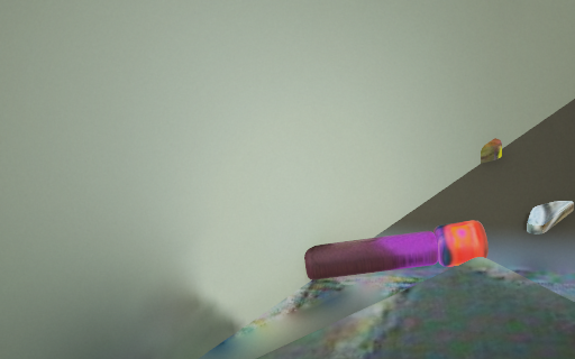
**the small whitish wedge at pixel (544,219) how wide**
1.3 centimeters

**Range to the small whitish wedge at pixel (544,219)?**
34.3 centimeters

**What's the length of the vector from the marker at pixel (454,247) to the small whitish wedge at pixel (544,219)?**
5.9 centimeters

